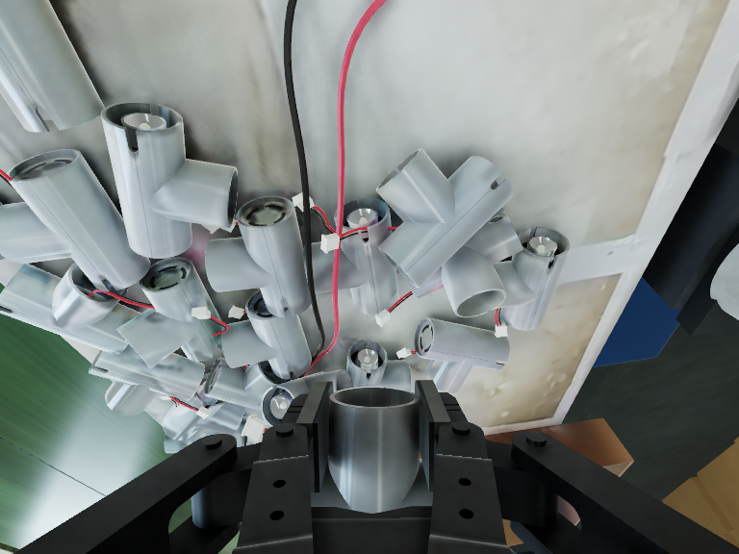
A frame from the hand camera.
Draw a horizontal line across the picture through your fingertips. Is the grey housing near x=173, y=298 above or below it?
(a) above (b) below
a

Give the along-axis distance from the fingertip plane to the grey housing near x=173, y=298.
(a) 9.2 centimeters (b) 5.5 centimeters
a

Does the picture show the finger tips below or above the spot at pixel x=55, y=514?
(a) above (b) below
a

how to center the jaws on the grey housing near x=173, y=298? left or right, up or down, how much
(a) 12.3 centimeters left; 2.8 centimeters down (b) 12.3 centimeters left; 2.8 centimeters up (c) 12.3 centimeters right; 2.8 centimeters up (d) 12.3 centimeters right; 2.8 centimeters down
b

